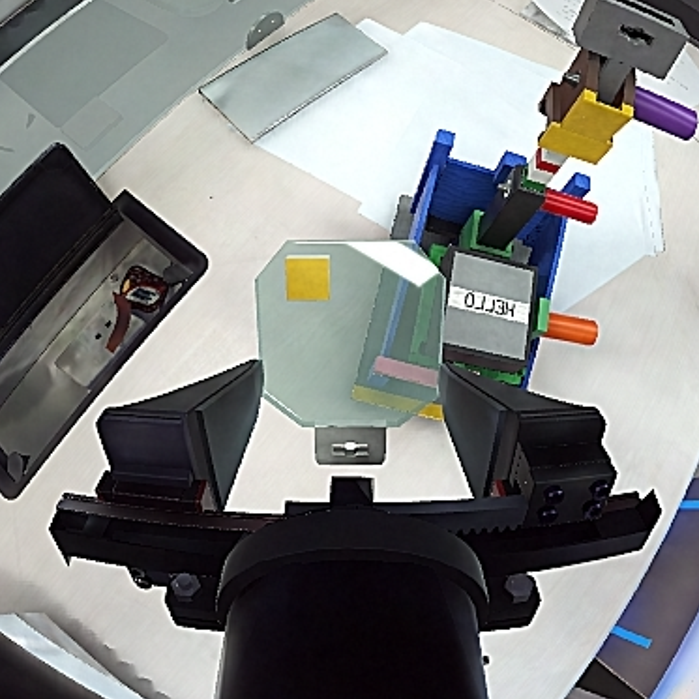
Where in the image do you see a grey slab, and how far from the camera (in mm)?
(283, 94), 434 mm

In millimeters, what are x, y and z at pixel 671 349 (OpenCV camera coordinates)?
(299, 8, 407)

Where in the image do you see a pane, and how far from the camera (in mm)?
[332,317], 191 mm

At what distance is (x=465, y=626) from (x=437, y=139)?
0.288 meters

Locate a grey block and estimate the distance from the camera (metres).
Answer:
[600, 17], 0.144 metres

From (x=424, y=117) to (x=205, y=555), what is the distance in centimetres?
43.9

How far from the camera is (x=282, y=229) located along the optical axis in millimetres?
406

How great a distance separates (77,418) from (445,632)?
35.5 centimetres

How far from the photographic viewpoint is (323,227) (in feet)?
1.341

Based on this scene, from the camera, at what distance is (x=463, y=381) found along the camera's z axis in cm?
17.0

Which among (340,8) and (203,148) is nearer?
(203,148)

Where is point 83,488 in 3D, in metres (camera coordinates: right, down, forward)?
(-0.202, 0.111, 0.345)

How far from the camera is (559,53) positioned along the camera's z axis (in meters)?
0.487

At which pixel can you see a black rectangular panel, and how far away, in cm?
(38, 242), 35.9 cm

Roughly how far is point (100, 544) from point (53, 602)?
29.9 cm

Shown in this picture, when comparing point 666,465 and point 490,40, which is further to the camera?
point 490,40

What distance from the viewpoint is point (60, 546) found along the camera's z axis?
0.400 feet

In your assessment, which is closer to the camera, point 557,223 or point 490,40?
point 557,223

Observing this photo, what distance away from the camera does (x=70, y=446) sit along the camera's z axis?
351 millimetres

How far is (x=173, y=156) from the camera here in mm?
416

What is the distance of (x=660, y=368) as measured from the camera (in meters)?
0.401
